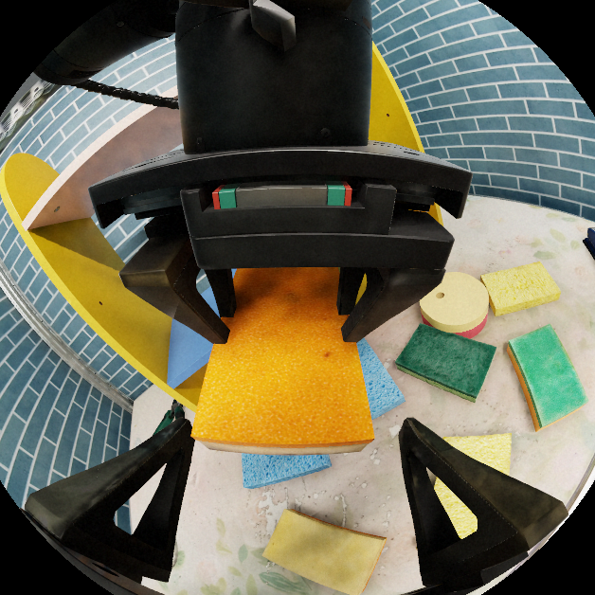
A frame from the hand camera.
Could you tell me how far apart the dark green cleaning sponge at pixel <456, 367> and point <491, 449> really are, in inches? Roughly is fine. About 4in
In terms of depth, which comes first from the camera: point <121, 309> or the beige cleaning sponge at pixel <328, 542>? The beige cleaning sponge at pixel <328, 542>
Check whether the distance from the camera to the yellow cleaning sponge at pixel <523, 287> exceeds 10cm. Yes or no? Yes
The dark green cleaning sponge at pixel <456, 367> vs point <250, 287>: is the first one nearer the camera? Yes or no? No
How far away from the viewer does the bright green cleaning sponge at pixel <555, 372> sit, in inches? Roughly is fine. About 6in
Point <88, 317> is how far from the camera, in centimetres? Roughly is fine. About 19cm
